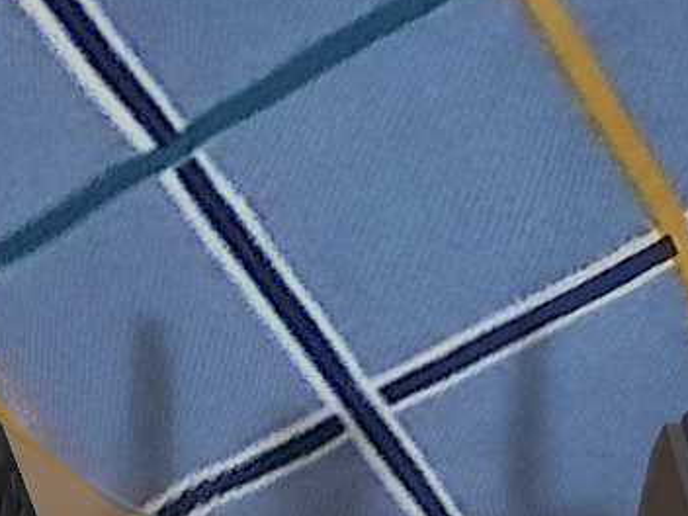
> Tell me how far into the scene the point at (x=442, y=147) sits, measured from the camera. No need to be exact.
About 21 cm.
> Looking at this photo, what's the depth of the point at (x=171, y=104)? No need to be exact.
Maybe 21 cm.
> The point at (x=425, y=260) — depth? No need to be exact.
It's about 23 cm away.
